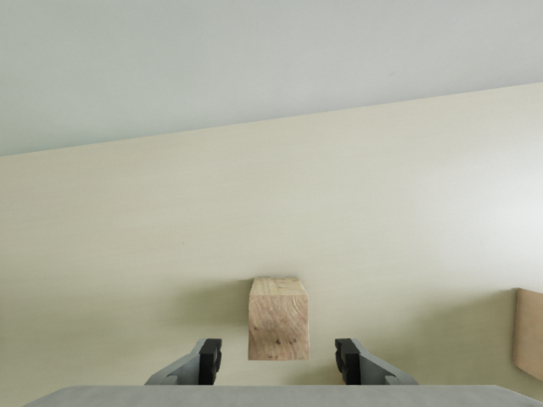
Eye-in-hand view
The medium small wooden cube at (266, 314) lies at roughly 14.2 cm from the camera.
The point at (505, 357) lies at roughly 18.3 cm from the camera.
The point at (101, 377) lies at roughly 18.0 cm from the camera.
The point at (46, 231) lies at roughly 20.0 cm from the camera.
